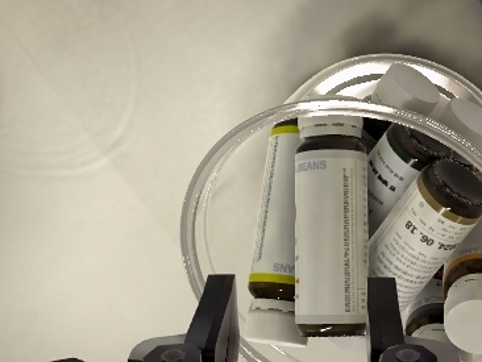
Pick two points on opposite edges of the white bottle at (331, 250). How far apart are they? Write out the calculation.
True span ≈ 6.4 cm
Endpoints: (331, 135), (331, 336)
Apparent span = 336 - 135 = 201 px
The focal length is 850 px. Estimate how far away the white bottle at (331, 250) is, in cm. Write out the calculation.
Depth = focal length × true span / apparent span = 850 × 6.4 / 201 = 27.1 cm
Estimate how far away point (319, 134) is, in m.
0.277
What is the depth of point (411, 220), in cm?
26.7
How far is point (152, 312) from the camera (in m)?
0.394
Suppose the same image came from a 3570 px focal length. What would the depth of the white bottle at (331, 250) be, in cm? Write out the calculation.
Depth = focal length × true span / apparent span = 3570 × 6.4 / 201 = 113.7 cm
